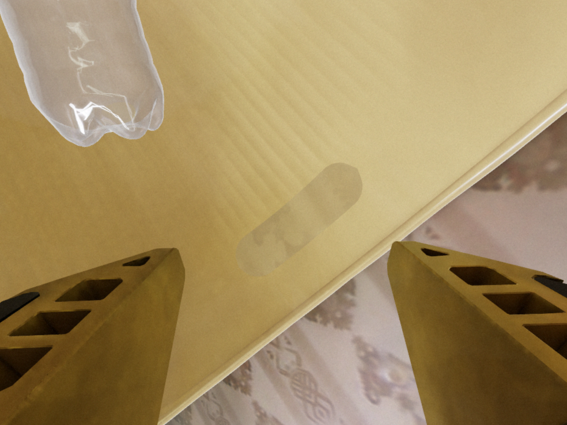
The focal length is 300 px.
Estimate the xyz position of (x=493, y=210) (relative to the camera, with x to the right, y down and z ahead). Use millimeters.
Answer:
(101, -1, 143)

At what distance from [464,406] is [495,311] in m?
0.02

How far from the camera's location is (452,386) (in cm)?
6.5

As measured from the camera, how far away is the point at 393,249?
94 millimetres

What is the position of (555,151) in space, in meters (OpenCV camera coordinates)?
(0.116, -0.026, 0.126)

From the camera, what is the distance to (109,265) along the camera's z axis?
0.08m

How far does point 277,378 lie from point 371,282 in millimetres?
131

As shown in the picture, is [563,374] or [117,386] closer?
[563,374]

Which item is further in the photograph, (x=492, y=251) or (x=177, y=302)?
(x=492, y=251)

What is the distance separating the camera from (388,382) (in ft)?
0.62

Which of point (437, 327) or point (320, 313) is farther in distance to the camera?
point (320, 313)

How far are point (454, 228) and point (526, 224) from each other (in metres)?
0.03

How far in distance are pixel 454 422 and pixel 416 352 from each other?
0.060 feet

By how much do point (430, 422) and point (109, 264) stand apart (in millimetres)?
93

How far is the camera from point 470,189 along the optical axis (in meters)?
0.15

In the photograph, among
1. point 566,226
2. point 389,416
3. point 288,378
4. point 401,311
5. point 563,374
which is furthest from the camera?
point 288,378

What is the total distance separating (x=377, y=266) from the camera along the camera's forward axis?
18.3 cm

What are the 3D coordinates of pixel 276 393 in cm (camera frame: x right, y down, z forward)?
(-0.6, 15.5, 25.6)

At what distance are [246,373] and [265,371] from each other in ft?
0.09

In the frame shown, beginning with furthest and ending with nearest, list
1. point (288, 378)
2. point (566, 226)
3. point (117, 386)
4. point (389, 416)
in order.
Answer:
point (288, 378) → point (389, 416) → point (566, 226) → point (117, 386)

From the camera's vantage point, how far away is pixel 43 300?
0.211ft

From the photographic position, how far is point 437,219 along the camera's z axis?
15.8 centimetres

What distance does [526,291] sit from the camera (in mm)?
61
